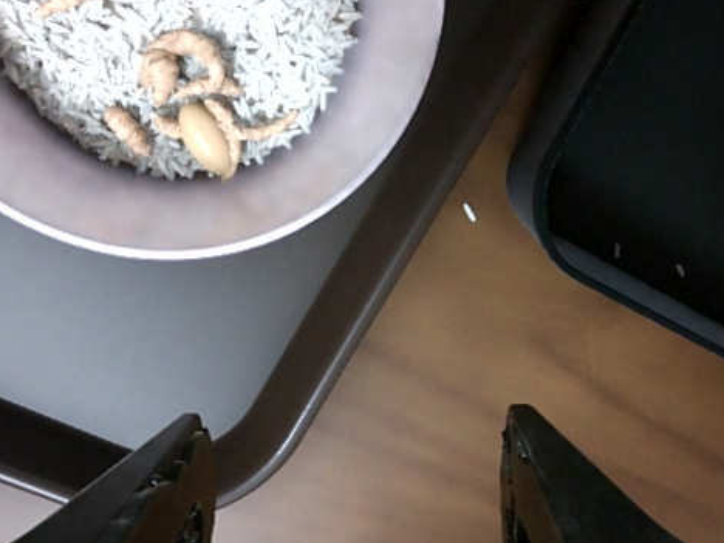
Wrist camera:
further back: point [700, 446] or point [225, 382] = point [700, 446]
depth of point [11, 262] (cm) = 20.4
point [376, 334] depth (cm) = 23.1
